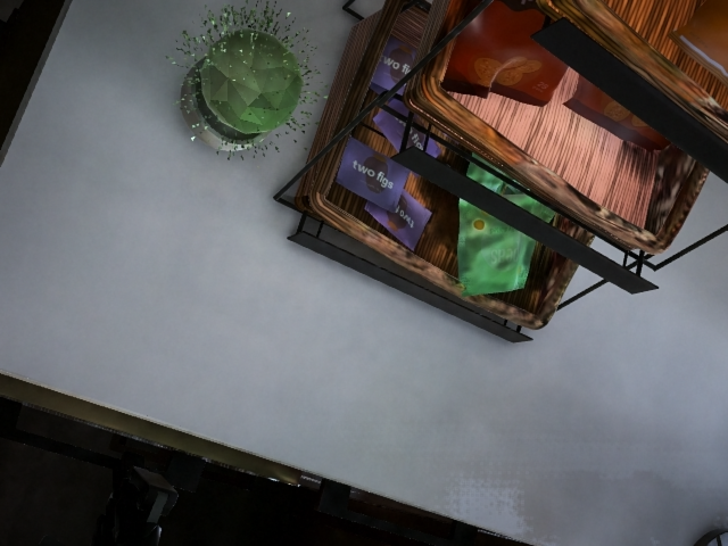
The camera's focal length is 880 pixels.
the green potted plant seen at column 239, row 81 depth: 691 millimetres
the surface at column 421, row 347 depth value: 883 millimetres
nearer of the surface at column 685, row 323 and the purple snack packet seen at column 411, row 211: The purple snack packet seen at column 411, row 211
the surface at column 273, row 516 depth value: 1717 millimetres
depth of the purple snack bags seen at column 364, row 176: 813 millimetres
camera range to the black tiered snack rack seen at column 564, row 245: 763 millimetres
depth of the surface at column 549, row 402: 969 millimetres
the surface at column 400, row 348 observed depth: 869 millimetres
